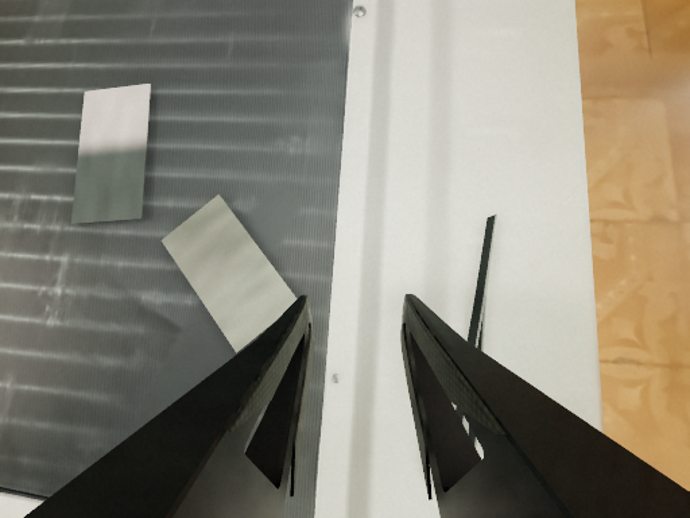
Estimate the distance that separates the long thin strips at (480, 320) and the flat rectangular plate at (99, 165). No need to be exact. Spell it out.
Twenty-eight centimetres
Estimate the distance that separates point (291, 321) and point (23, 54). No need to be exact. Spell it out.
Thirty-three centimetres
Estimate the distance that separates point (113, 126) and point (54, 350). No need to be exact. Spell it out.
Sixteen centimetres
